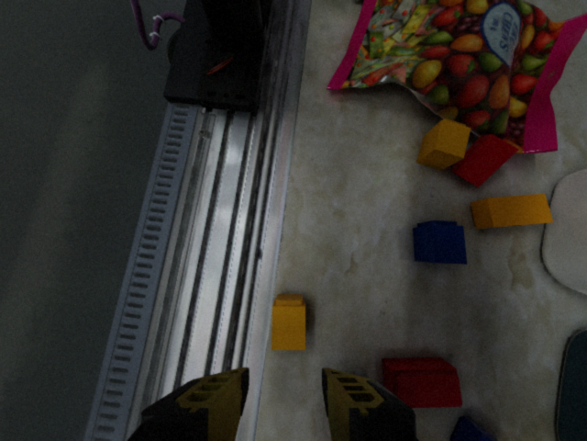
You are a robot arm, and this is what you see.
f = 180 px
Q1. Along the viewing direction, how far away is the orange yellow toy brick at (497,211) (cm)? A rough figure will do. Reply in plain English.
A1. 20 cm or so.

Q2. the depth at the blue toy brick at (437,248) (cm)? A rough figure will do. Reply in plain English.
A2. Somewhere near 18 cm.

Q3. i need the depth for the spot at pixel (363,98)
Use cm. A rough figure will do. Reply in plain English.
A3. Somewhere near 24 cm.

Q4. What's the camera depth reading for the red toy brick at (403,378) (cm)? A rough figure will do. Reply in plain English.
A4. I'd say 17 cm.

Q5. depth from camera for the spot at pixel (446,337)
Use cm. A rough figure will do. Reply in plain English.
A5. Roughly 20 cm from the viewpoint.

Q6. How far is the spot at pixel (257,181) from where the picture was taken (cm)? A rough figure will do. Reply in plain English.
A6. The depth is 25 cm.

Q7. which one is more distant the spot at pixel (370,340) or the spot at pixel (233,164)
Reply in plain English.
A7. The spot at pixel (233,164), by depth.

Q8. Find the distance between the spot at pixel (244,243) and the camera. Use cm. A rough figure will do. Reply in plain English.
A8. Roughly 22 cm.

